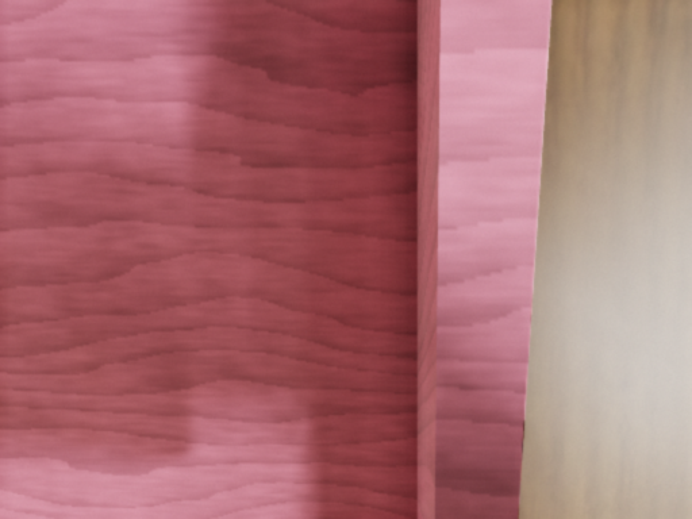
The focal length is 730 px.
Does the point at x=672, y=123 fall at a range of less than 14 cm from the camera? Reply YES or NO.
Answer:
YES
Does the point at x=300, y=379 fall at a range of less than 6 cm from the camera? Reply YES or NO.
Answer:
NO
Does the point at x=410, y=81 fall at a range of less than 4 cm from the camera? Reply YES or NO.
Answer:
NO
Does the point at x=348, y=360 fall at a range of less than 4.2 cm from the camera? Reply YES or NO.
Answer:
NO
Does the point at x=633, y=14 fall at a range of less than 3.7 cm from the camera? Reply YES or NO.
Answer:
NO
Does the point at x=315, y=258 fall at a range of less than 4 cm from the camera? Reply YES or NO.
Answer:
NO
Along the viewing direction, how far away is the point at x=143, y=488? [centimetres] Just the number.
Answer:
11.4
